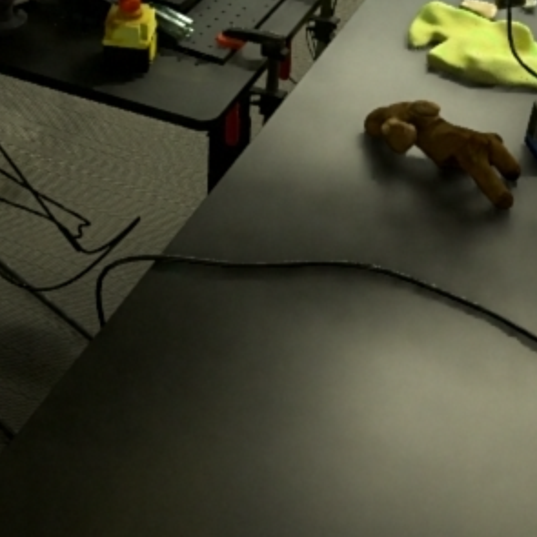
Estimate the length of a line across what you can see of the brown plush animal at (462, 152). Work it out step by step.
Actual size ~ 20.5 cm
Opposite edges: (380, 107), (514, 180)
Size in the image = sqrt((514 - 380)**2 + (180 - 107)**2) = 153 px
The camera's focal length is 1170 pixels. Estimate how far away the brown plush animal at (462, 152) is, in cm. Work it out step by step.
Distance = focal length * actual size / size in the image = 1170 * 20.5 / 153 = 156.8 cm
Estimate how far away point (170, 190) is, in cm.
270.8
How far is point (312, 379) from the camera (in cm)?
128.3
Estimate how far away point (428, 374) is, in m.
1.298
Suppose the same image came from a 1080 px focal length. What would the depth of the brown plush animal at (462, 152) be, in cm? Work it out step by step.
Distance = focal length * actual size / size in the image = 1080 * 20.5 / 153 = 144.7 cm
